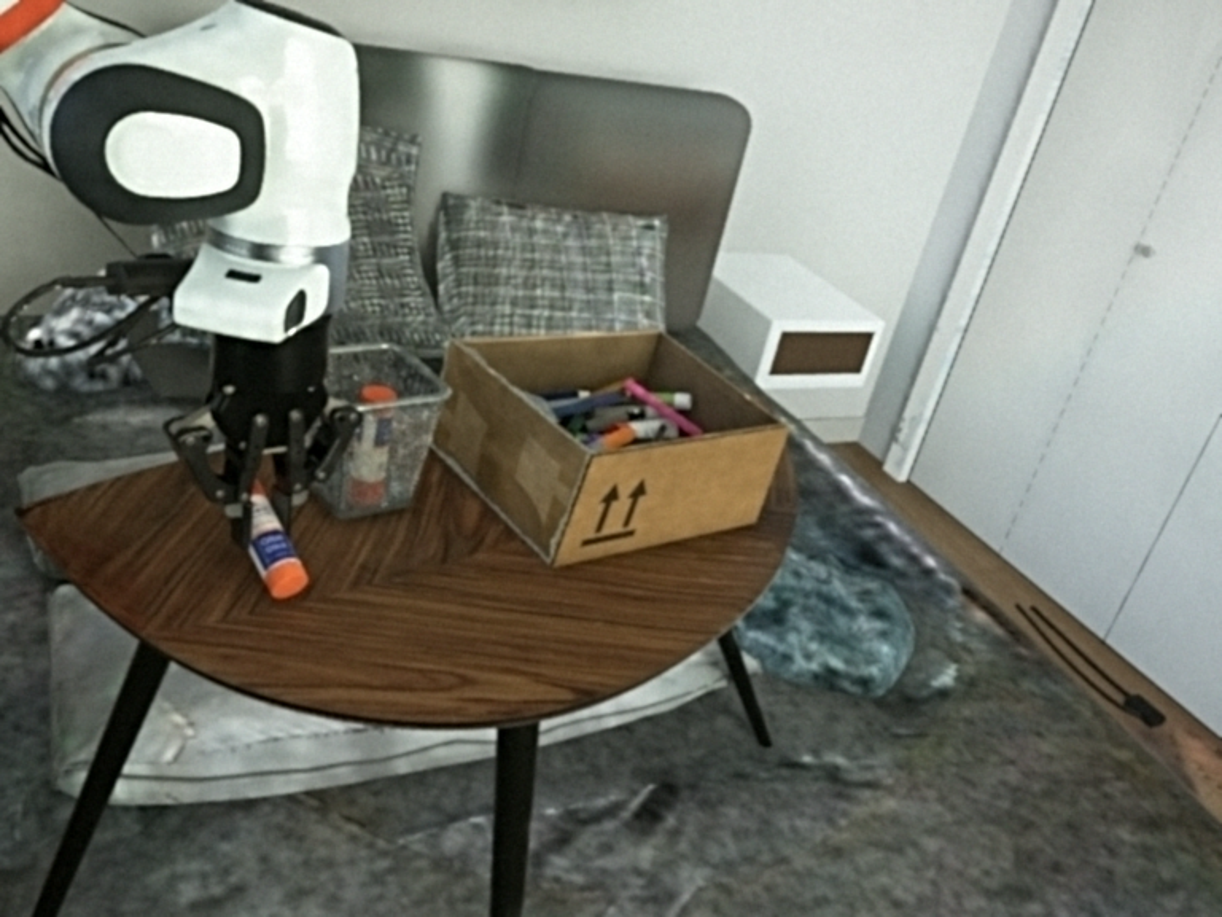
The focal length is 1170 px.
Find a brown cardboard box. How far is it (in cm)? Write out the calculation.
Pixel: (498, 378)
Edges: (439, 454), (786, 440)
Apparent size = √((786 - 439)² + (454 - 440)²) = 347 px
Real size ≈ 30.3 cm
Distance = focal length × real size / apparent size = 1170 × 30.3 / 347 = 102.2 cm
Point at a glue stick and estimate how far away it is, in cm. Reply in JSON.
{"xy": [285, 569], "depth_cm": 79.8}
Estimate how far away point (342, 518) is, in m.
0.917
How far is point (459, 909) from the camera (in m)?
1.247
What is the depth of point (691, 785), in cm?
148.5
